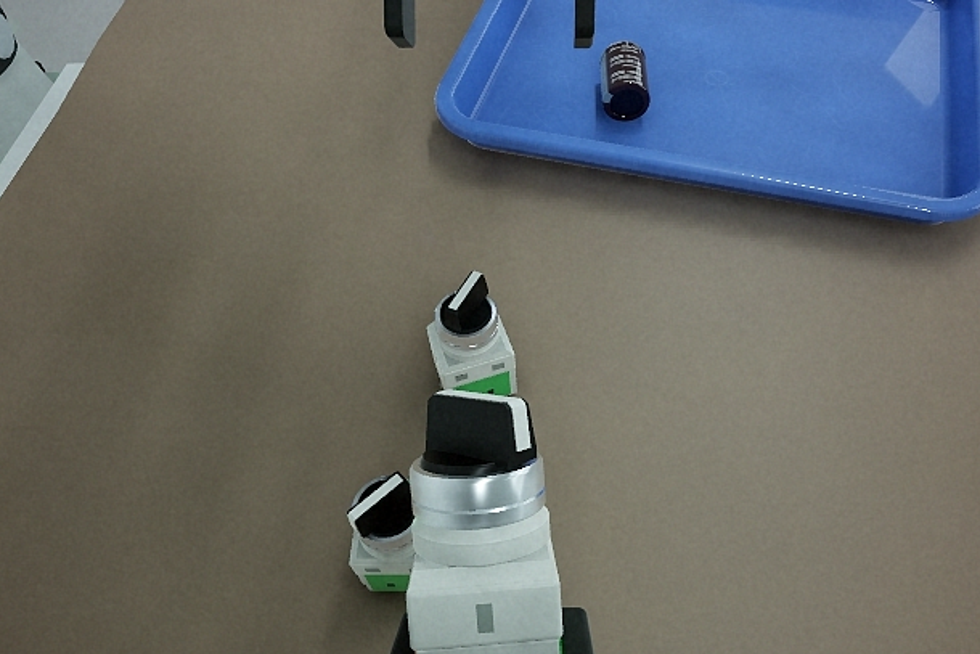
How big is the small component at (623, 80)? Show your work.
Real size ~ 5.1 cm
Opposite edges: (620, 42), (628, 120)
Size in the image = sqrt((628 - 620)**2 + (120 - 42)**2) = 78 px
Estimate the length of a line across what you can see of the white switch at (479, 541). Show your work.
Real size ~ 2.9 cm
Opposite edges: (413, 543), (550, 540)
Size in the image = sqrt((550 - 413)**2 + (543 - 540)**2) = 137 px
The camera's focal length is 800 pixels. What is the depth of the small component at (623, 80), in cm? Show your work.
Distance = focal length * real size / size in the image = 800 * 5.1 / 78 = 52.3 cm
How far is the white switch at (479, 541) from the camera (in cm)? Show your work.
Distance = focal length * real size / size in the image = 800 * 2.9 / 137 = 16.9 cm
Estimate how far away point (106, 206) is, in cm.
48.8
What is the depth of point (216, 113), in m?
0.535
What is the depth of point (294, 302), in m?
0.440
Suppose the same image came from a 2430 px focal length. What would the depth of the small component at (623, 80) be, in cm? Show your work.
Distance = focal length * real size / size in the image = 2430 * 5.1 / 78 = 158.9 cm
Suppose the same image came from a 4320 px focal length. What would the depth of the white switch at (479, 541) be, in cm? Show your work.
Distance = focal length * real size / size in the image = 4320 * 2.9 / 137 = 91.4 cm
